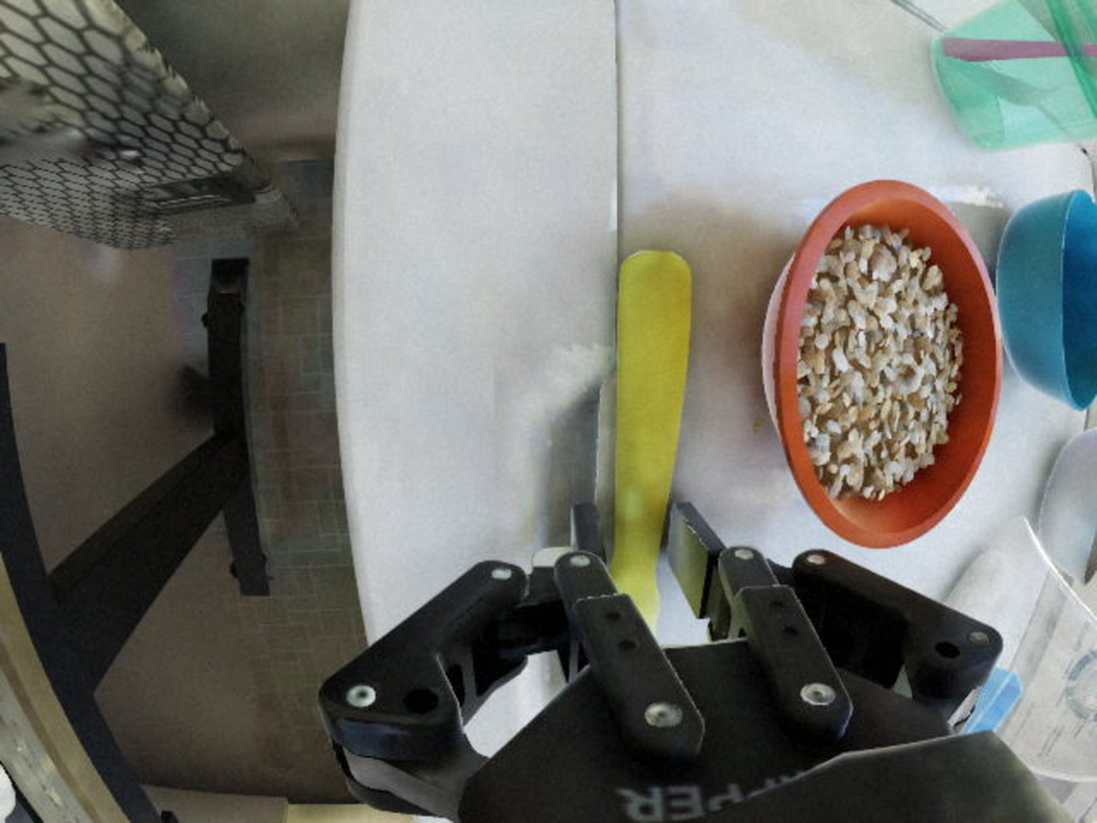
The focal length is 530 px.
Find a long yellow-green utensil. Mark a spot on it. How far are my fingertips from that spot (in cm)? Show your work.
Where the fingertips would meet: pixel (632, 530), depth ≈ 16.8 cm
Long yellow-green utensil: pixel (638, 463), depth ≈ 15.6 cm
Ahead = object depth - fingertip depth = 15.6 - 16.8 = -1.2 cm
Right of the fingertips ≈ 0.0 cm
Down from the fingertips ≈ -2.3 cm
Distance = √(ahead² + right² + down²) = √((-1.2)² + 0.0² + (-2.3)²) = 2.6 cm
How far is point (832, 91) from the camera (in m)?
0.151
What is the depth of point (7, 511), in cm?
22.1
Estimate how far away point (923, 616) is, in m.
0.087
